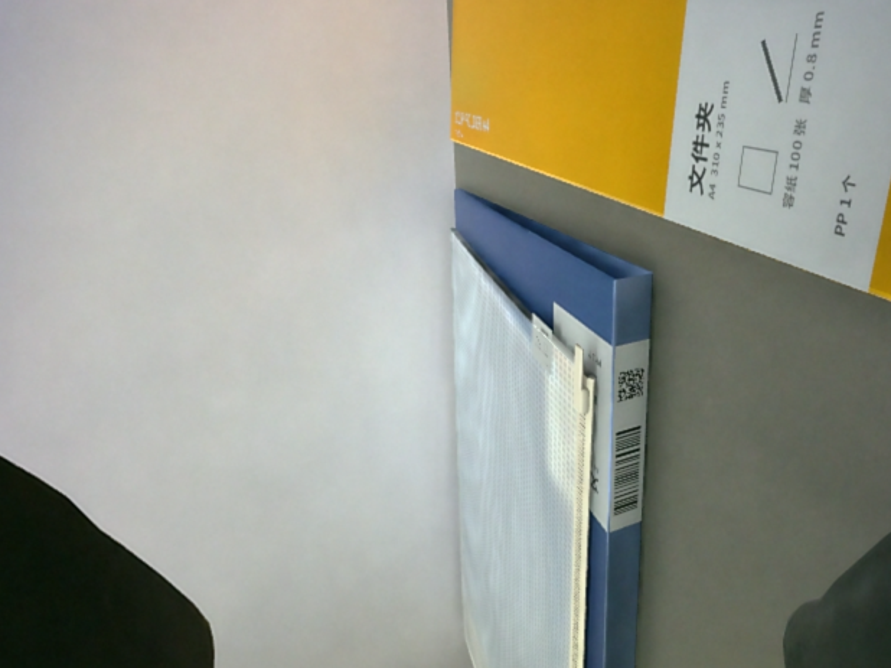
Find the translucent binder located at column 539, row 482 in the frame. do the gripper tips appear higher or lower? lower
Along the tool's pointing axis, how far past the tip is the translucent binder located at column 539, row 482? about 24 cm
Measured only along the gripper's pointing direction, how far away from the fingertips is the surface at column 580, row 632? about 20 cm
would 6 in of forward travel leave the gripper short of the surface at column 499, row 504 yes
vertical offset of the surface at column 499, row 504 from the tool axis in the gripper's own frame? 12 cm down
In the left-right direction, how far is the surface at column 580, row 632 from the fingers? 4 cm right
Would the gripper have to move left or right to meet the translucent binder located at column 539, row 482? right
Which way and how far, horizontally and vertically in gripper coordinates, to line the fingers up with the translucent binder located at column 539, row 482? 2 cm right, then 7 cm down
